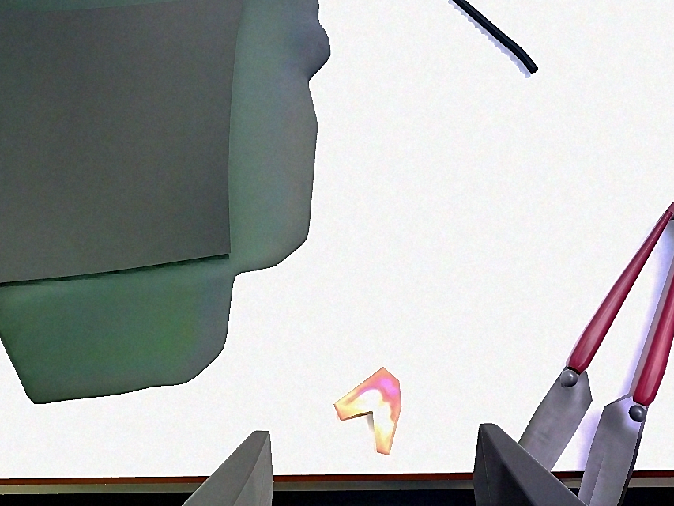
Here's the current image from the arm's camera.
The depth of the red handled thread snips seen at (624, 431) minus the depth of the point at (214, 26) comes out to -7.1cm.
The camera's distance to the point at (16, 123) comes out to 21.2cm.
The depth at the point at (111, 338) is 17.5cm.
